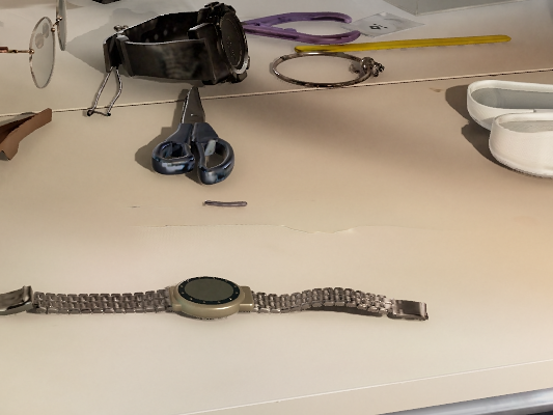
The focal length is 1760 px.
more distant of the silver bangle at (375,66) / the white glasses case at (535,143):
The silver bangle
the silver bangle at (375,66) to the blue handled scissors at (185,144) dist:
20.0 cm
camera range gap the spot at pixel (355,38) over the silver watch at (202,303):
38.7 cm
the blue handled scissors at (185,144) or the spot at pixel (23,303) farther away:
The blue handled scissors at (185,144)
